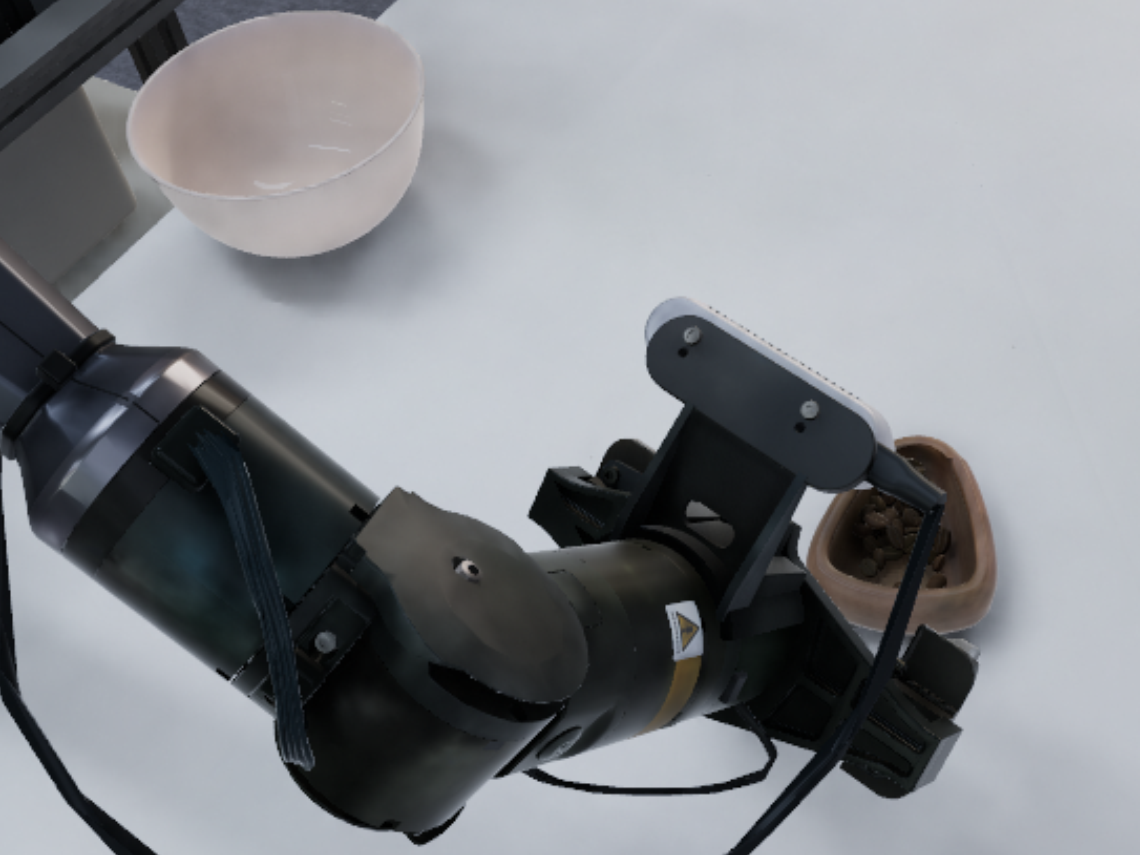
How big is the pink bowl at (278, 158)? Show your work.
Physical size ≈ 14.6 cm
Edges: (126, 134), (421, 134)
Size in the image = 421 - 126 = 295 px
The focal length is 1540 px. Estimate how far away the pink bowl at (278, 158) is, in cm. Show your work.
Distance = focal length × physical size / size in the image = 1540 × 14.6 / 295 = 76.2 cm
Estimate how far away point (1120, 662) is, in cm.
61.2
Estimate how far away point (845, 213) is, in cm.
78.3
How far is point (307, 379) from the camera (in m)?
0.744
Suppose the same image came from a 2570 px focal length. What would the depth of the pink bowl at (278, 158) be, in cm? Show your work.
Distance = focal length × physical size / size in the image = 2570 × 14.6 / 295 = 127.2 cm
